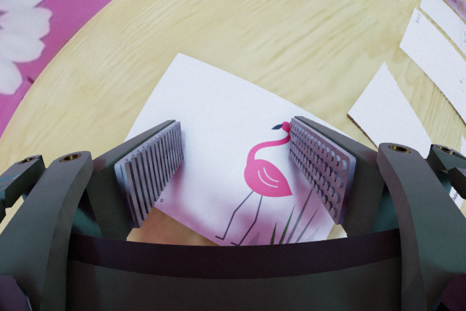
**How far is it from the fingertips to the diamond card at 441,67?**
The gap is 217 millimetres.

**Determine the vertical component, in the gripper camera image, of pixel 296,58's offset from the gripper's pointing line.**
Approximately 49 millimetres up.

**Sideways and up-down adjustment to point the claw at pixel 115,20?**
Move 106 millimetres to the left and 95 millimetres up.

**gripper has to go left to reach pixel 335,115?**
no

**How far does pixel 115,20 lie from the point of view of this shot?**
The camera is 148 millimetres from pixel 115,20.

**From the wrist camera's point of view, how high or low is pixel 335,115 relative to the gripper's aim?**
Roughly 14 millimetres up.

